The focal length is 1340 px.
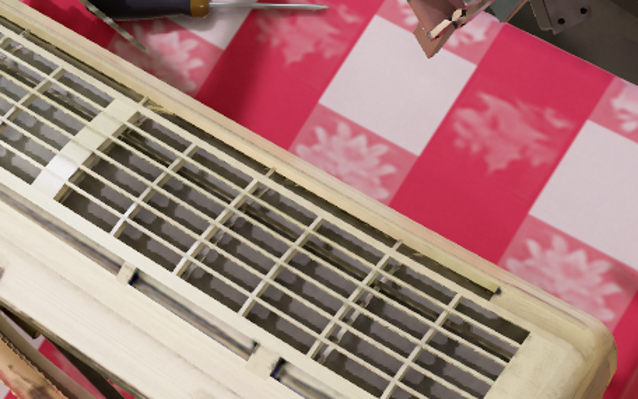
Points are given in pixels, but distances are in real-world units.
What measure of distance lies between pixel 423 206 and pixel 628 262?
6.47 inches

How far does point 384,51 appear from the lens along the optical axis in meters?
1.107

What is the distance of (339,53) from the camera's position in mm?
1116

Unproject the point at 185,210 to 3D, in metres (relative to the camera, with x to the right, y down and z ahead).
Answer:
(-0.083, 0.007, 0.831)

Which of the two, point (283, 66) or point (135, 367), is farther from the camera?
point (283, 66)

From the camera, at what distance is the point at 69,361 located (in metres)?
1.104

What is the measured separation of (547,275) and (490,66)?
177 mm

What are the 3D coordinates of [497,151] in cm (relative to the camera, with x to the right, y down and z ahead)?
(14.1, -3.8, 106.3)

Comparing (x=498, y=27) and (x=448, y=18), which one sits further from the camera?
(x=498, y=27)

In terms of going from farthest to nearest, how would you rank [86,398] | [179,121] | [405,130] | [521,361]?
[405,130]
[86,398]
[179,121]
[521,361]

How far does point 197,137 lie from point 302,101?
0.915 ft

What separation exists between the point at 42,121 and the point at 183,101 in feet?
0.313

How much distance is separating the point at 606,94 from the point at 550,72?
0.157ft

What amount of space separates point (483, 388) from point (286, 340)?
0.381ft

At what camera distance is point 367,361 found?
772 millimetres

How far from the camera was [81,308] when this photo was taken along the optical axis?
803 millimetres

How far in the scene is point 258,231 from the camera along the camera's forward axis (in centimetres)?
82.2

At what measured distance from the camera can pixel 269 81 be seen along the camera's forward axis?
112.5cm

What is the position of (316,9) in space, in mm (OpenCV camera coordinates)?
(-2, -160, 1126)

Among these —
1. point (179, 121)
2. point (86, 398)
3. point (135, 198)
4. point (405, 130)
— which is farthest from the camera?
point (405, 130)

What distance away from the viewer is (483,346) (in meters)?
0.776

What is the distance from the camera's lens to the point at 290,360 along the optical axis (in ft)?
2.479
